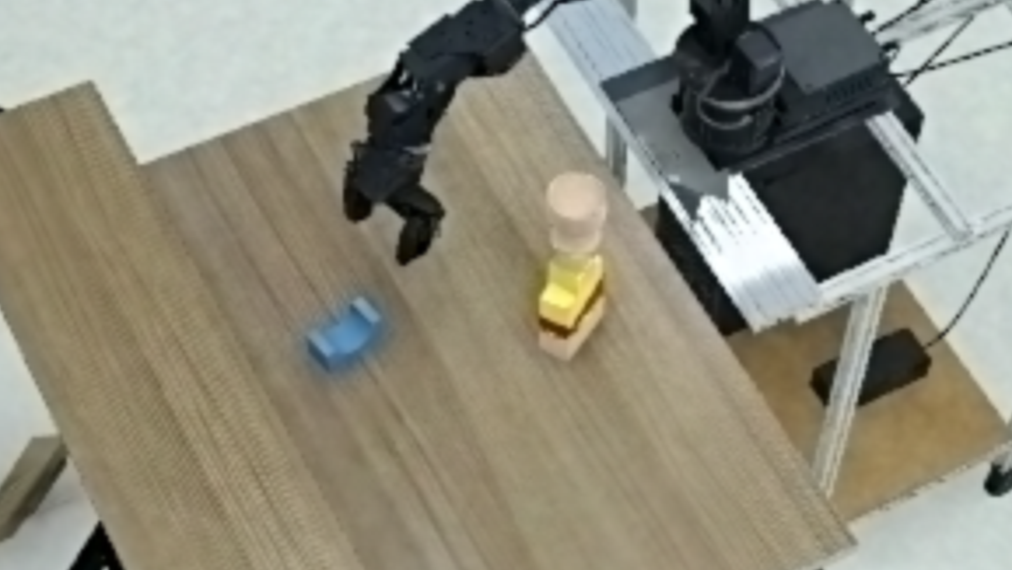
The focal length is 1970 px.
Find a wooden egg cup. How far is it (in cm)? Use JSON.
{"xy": [579, 218], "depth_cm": 155.6}
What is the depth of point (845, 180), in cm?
224.0
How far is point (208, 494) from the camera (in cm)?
149.4
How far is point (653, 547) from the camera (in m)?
1.65
